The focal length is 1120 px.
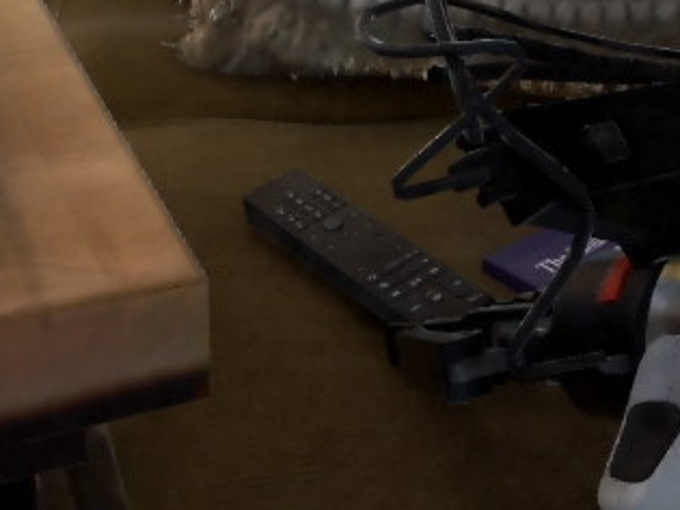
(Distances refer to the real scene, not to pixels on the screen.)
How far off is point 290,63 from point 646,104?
0.466m

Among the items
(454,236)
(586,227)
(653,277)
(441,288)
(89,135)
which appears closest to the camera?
(89,135)

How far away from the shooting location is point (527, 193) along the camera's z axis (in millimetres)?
387

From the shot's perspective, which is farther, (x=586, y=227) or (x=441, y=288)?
(x=441, y=288)

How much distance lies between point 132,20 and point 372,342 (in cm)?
47.8

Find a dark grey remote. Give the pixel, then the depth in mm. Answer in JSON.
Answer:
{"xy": [305, 234], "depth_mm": 628}

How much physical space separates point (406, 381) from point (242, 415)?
0.264 ft

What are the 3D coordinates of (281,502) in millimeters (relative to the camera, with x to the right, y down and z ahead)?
(-26, 108, 484)

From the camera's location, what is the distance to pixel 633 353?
0.419 m

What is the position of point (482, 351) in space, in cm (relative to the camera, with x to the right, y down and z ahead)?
(6.1, 4.1, 47.8)

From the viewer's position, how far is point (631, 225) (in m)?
0.409

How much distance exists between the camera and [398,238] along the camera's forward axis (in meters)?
0.613

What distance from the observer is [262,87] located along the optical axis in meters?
0.853

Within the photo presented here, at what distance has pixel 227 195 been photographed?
0.711 metres

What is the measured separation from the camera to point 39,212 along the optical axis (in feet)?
0.776

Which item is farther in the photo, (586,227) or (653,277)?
(653,277)

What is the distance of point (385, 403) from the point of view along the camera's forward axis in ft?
1.791
